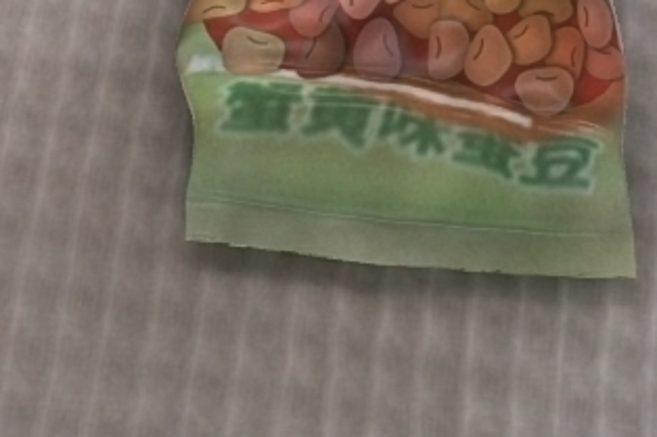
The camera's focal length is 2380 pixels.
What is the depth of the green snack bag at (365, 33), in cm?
42.7
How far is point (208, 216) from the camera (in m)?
0.421
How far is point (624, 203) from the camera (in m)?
0.417
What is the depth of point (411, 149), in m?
0.414
